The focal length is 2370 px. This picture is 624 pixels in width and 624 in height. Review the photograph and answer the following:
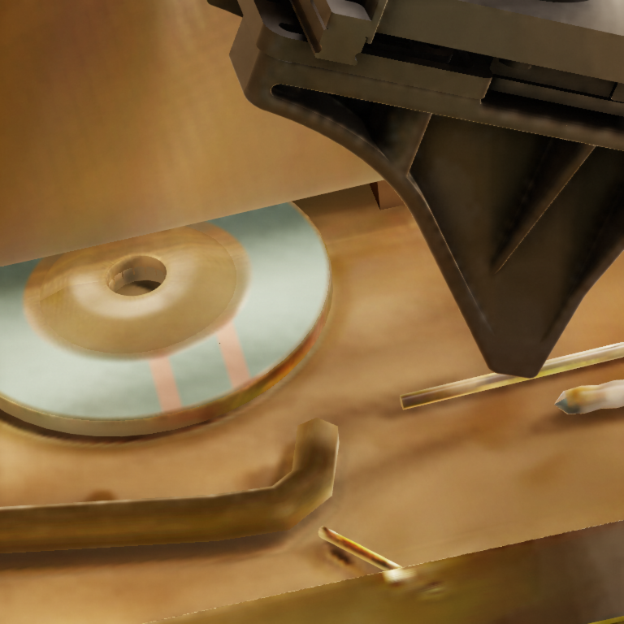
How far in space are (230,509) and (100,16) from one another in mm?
125

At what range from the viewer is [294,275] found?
606mm

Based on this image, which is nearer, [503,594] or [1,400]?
[503,594]

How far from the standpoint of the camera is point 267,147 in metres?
0.61

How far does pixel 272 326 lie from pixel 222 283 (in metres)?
0.02

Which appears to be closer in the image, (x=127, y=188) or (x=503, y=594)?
(x=503, y=594)

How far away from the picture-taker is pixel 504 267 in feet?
1.76

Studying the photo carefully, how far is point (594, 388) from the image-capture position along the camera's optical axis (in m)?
0.56

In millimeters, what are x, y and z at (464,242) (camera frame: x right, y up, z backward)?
(34, 16, -530)

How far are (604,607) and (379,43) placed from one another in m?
0.13

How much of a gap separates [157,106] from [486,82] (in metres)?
0.13

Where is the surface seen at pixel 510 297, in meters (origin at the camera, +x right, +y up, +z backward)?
(0.045, 0.003, -0.543)

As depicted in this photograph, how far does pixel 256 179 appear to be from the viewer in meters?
0.61

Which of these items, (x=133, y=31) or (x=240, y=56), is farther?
(x=133, y=31)

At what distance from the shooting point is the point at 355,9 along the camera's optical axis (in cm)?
46.2

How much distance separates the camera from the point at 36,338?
59.8 cm

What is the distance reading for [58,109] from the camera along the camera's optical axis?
58.6 cm
